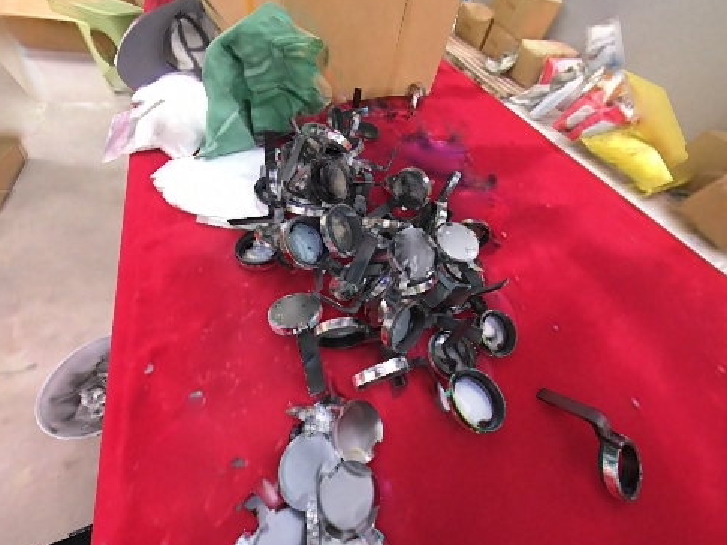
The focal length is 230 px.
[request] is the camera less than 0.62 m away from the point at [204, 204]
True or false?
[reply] true
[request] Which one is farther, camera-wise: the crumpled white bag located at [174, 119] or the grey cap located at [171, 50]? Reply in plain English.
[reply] The grey cap, by depth.
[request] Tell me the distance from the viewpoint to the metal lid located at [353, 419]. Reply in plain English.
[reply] 0.271 m.
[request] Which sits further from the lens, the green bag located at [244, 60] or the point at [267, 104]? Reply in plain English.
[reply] The point at [267, 104], I'd say.
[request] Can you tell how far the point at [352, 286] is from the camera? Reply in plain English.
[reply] Depth: 0.306 m.
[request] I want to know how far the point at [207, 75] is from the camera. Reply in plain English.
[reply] Somewhere near 0.411 m.
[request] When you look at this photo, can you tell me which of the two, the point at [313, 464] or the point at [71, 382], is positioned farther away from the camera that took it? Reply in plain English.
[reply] That's the point at [71, 382].
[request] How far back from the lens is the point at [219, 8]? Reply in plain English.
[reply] Roughly 0.603 m.
